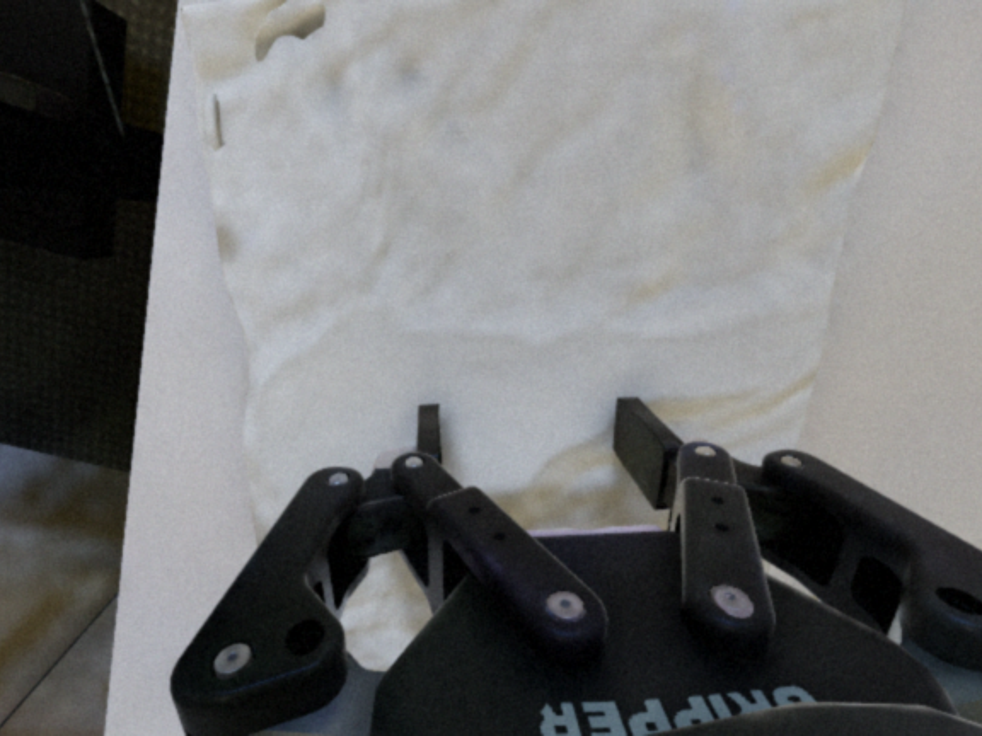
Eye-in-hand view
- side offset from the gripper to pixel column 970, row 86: right: 0.189 metres
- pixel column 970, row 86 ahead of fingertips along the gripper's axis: 0.054 metres
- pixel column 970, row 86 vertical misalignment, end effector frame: up: 0.122 metres
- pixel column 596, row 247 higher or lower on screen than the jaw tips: higher
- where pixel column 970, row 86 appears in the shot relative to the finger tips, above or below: above
